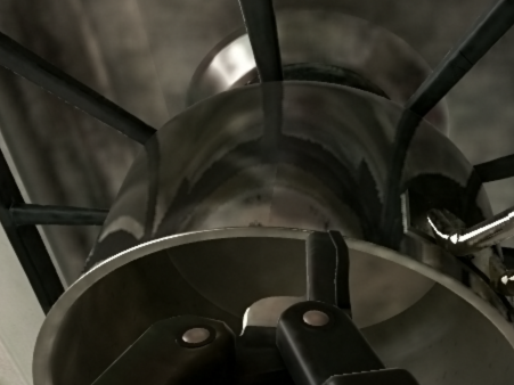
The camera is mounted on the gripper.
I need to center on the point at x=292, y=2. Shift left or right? Looks like left.
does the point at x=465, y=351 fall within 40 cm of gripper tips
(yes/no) Yes.
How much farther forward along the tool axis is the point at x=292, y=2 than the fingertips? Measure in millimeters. 213 mm along the approach axis.
